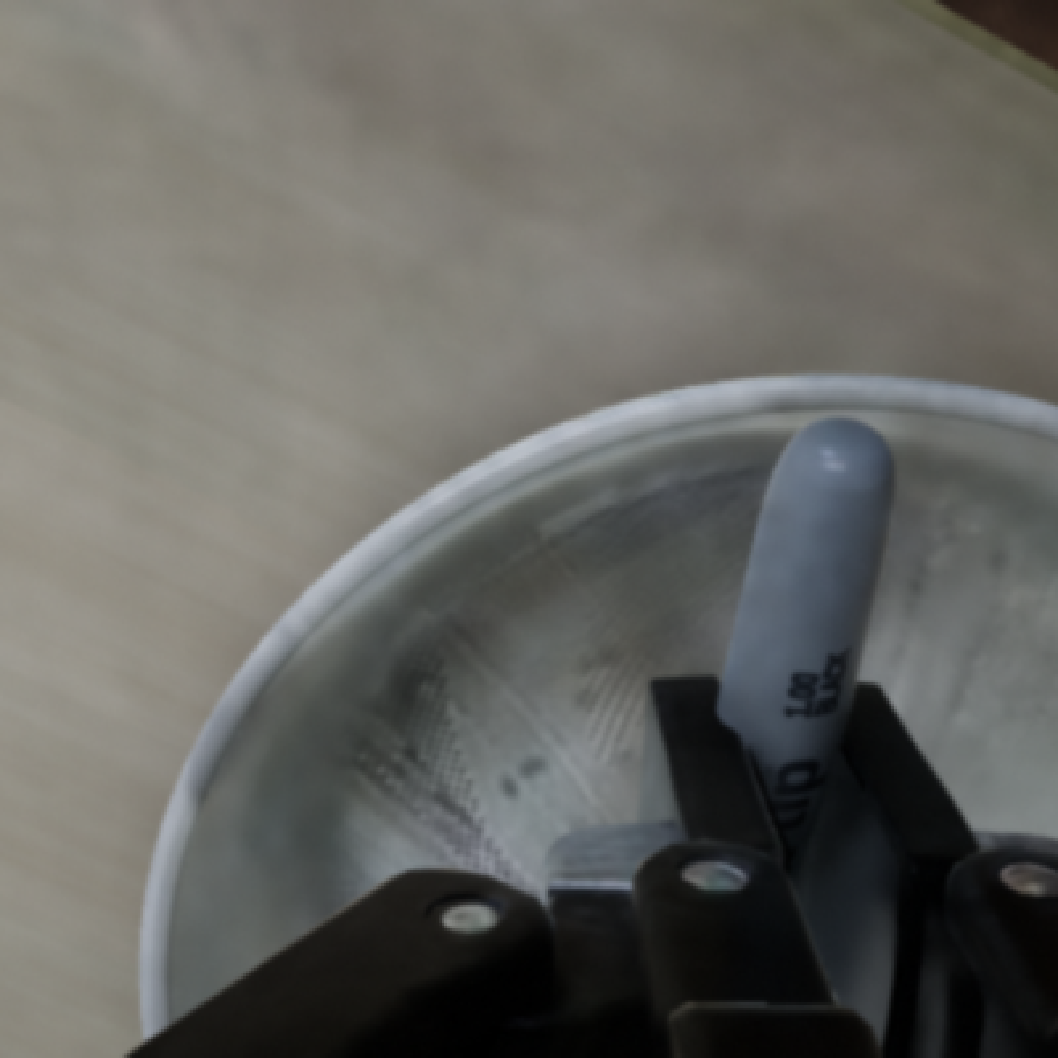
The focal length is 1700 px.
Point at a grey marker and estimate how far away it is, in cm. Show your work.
Location: (800, 710)
Opposite edges: (733, 632), (862, 661)
Size in pixels = sqrt((862 - 733)**2 + (661 - 632)**2) = 132 px
True size ~ 1.1 cm
Distance from the camera = focal length * true size / size in pixels = 1700 * 1.1 / 132 = 14.2 cm
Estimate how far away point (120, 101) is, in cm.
20.6
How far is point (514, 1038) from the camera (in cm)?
11.4
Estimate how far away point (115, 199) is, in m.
0.210
